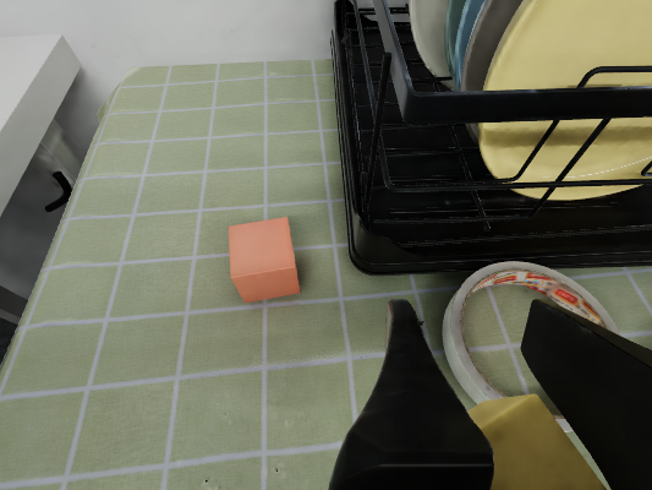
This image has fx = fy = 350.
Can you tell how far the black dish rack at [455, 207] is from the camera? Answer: 23.9 centimetres
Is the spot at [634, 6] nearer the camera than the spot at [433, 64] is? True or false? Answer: true
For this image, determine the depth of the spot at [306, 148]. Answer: 28.9 centimetres
